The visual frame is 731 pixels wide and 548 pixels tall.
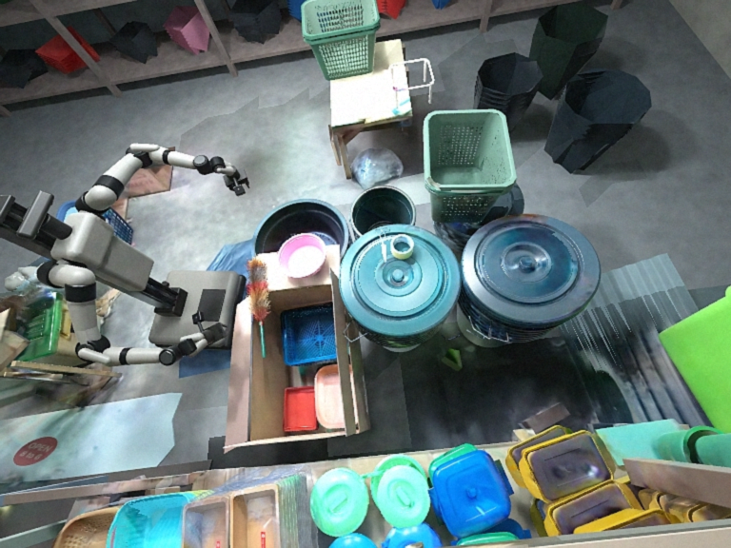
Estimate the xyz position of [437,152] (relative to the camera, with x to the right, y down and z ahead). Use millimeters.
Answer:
(355, -599, 1679)

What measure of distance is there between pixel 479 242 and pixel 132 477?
222.0 cm

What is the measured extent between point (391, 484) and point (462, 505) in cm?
23.8

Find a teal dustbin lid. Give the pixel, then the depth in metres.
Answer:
[430,293], 1.362 metres

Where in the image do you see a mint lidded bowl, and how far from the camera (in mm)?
(332, 499), 1128 mm

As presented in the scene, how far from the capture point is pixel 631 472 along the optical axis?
1.020 meters

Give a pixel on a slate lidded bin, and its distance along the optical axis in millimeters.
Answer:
[550, 293], 1251 millimeters

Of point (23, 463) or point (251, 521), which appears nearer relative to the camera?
point (251, 521)

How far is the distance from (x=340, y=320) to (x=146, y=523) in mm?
915

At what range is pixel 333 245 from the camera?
5.724 ft

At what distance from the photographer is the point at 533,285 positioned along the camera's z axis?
1.288 meters

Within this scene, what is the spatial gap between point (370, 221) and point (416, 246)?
630mm

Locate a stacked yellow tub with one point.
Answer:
[563,516]

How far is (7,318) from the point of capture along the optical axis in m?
1.668

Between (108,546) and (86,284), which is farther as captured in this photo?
(86,284)

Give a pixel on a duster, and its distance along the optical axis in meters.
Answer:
(256, 303), 1.604 meters

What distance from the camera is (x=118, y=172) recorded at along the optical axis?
1.356 meters

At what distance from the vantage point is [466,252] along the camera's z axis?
4.686ft

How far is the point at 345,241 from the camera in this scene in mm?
1763

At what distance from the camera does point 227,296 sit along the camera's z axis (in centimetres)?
206.1

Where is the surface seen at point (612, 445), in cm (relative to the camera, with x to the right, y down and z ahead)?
(84.4, 58.7, 116.3)

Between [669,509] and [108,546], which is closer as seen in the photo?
[669,509]
